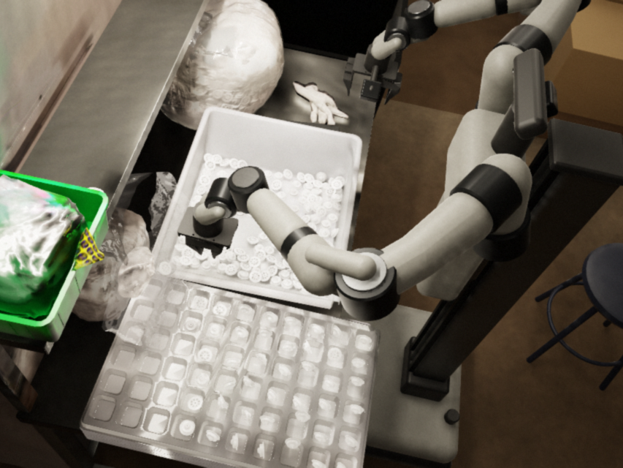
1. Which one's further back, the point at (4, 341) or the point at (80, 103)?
point at (80, 103)
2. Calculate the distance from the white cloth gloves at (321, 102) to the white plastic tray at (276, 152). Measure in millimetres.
258
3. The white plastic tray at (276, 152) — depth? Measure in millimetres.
1502
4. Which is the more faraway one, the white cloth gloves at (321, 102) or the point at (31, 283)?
white cloth gloves at (321, 102)
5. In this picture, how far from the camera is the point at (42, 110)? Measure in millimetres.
1031
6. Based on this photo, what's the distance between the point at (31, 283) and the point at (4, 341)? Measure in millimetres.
116
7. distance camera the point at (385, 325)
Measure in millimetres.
1907
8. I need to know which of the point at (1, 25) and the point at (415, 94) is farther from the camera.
point at (415, 94)
